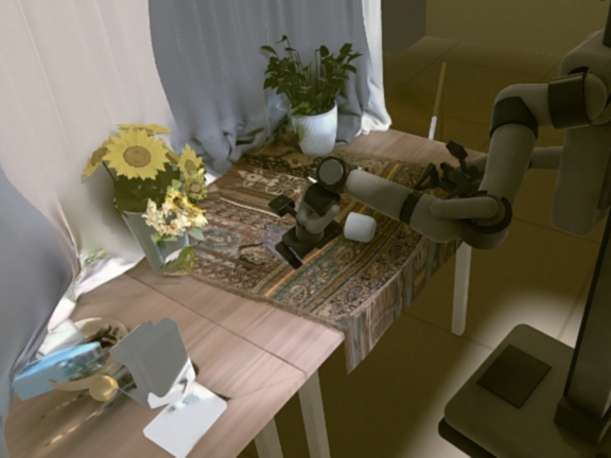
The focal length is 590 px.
how far is it the potted plant @ column 320, row 139 to the spot at pixel column 598, row 284
Answer: 0.91 metres
Estimate depth: the spot at pixel column 502, row 97.
Answer: 1.10 metres
whether the white cup @ column 365, row 227 is farther from the viewer than the blue packet @ column 27, row 383
Yes or no?
Answer: yes
